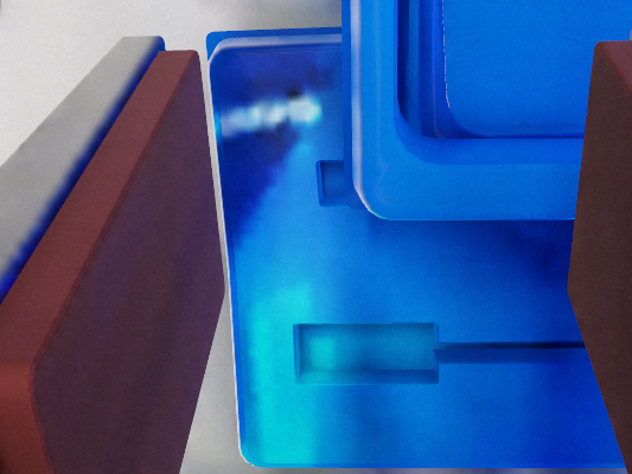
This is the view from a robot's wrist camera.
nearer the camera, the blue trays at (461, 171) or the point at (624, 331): the point at (624, 331)
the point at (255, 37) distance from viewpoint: 7.9 inches
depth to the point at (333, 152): 7.3 inches
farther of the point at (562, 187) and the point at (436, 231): the point at (436, 231)
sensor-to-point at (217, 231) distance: 3.1 inches
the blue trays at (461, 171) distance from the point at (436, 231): 2.2 inches
